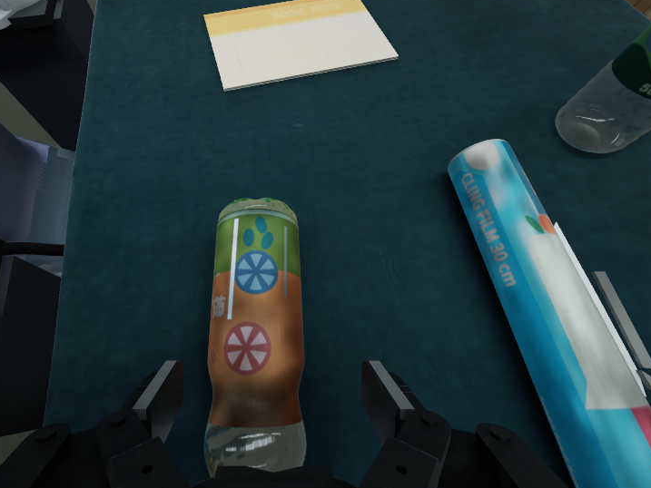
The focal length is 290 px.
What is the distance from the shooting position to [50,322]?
0.235 meters

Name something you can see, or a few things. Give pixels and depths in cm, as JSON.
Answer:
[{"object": "booklet", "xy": [325, 37], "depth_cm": 37.7}, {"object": "plastic wrap roll", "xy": [575, 324], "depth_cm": 21.2}, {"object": "clear water bottle", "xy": [627, 110], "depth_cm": 30.1}]

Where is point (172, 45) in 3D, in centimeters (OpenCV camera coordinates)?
(-19.7, -25.1, 34.1)

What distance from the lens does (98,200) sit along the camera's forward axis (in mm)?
238

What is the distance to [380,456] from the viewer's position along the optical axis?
3.08 inches

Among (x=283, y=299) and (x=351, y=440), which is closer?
(x=283, y=299)

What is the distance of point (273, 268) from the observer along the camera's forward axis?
6.99 inches

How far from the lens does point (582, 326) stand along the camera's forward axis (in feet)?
0.694

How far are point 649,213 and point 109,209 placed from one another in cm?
48.9

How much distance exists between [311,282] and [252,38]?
32.3 cm

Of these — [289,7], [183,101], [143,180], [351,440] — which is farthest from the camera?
[289,7]

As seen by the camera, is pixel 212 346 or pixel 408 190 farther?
pixel 408 190

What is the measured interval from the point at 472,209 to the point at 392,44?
0.257 meters

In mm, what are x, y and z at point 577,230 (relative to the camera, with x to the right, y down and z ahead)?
(210, -11, 306)

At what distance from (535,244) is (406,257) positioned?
0.270ft

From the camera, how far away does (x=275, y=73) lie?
33.7cm

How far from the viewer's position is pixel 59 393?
0.173 metres

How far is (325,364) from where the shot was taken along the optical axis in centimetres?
21.7
